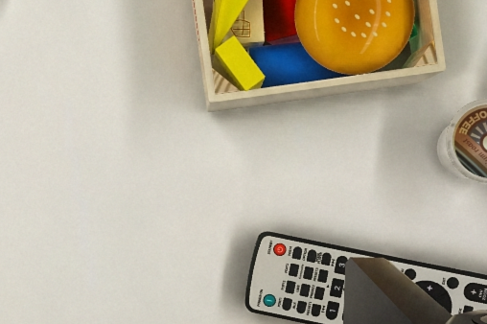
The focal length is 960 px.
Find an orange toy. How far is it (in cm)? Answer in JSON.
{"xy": [347, 19], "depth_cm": 53.7}
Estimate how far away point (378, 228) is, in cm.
59.1
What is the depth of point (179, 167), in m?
0.60
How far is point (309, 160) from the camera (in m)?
0.59
